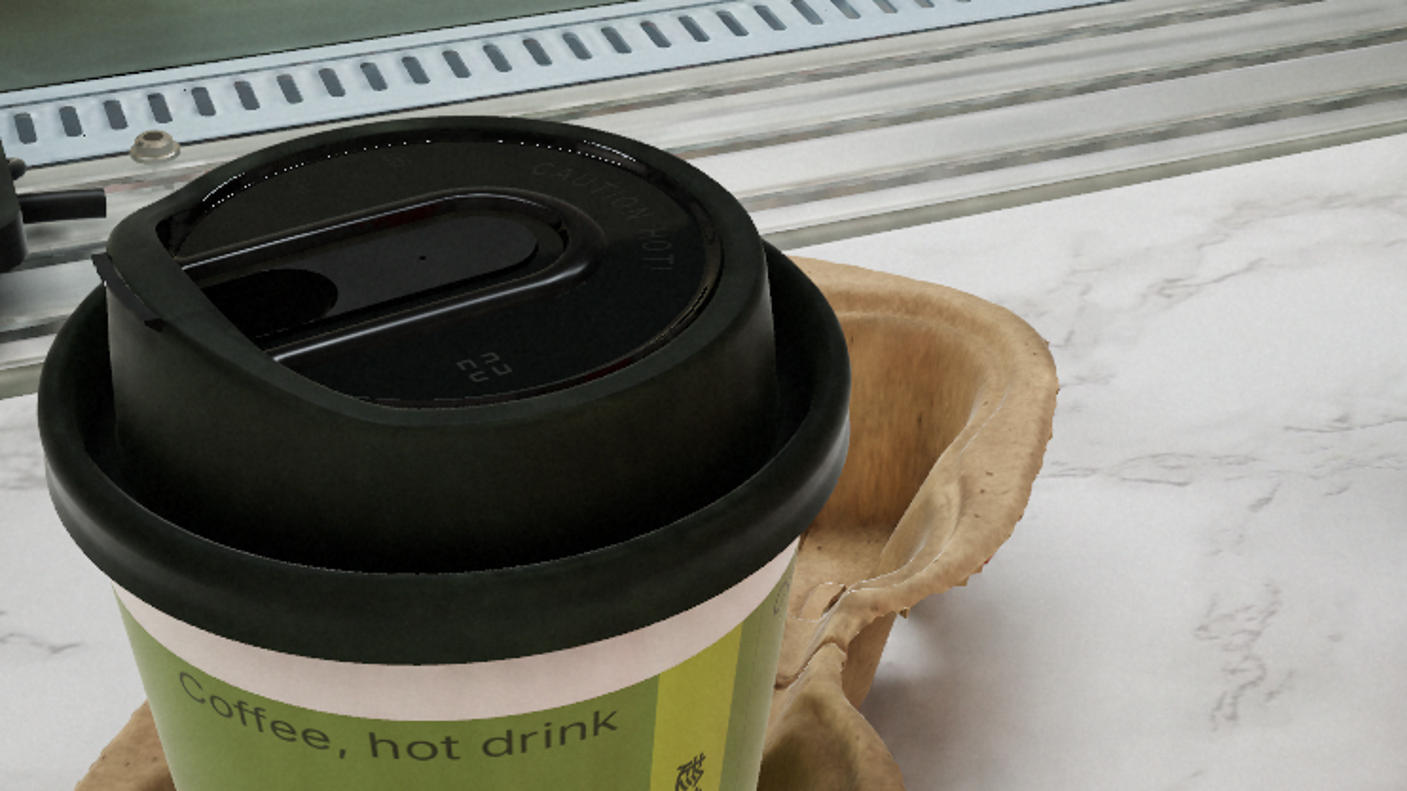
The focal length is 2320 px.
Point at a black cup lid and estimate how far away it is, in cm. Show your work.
Location: (414, 344)
Endpoints: (38, 390), (850, 390)
Span in pixels = 850 - 38 = 812 px
Physical span ≈ 8.8 cm
Distance = focal length * physical span / span in pixels = 2320 * 8.8 / 812 = 25.1 cm
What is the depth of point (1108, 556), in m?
0.425
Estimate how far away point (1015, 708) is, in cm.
39.0
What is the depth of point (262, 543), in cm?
23.4
